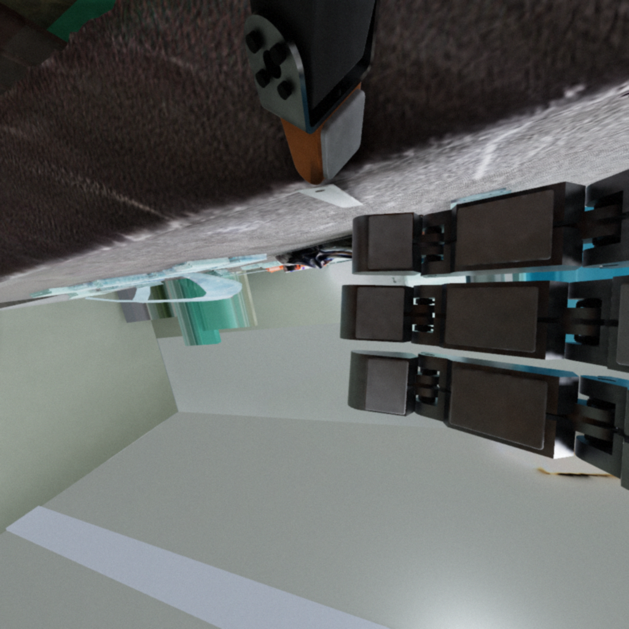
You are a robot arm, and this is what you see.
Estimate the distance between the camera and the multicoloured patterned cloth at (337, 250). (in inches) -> By my estimate, the multicoloured patterned cloth at (337, 250) is 19.6 inches from the camera.
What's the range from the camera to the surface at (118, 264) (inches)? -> Measured from the camera, the surface at (118, 264) is 11.9 inches away.
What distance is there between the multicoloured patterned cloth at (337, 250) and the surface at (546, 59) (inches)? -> The distance of the multicoloured patterned cloth at (337, 250) from the surface at (546, 59) is about 16.1 inches.
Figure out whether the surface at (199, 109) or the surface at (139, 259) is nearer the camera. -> The surface at (139, 259) and the surface at (199, 109) differ in depth, and the closer of them is the surface at (199, 109).
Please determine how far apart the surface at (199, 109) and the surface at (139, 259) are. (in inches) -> As the crow flies, the surface at (199, 109) to the surface at (139, 259) is 8.2 inches.
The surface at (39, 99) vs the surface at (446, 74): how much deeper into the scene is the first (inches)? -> Along the viewing axis, the surface at (39, 99) lies beyond the surface at (446, 74) by 3.2 inches.
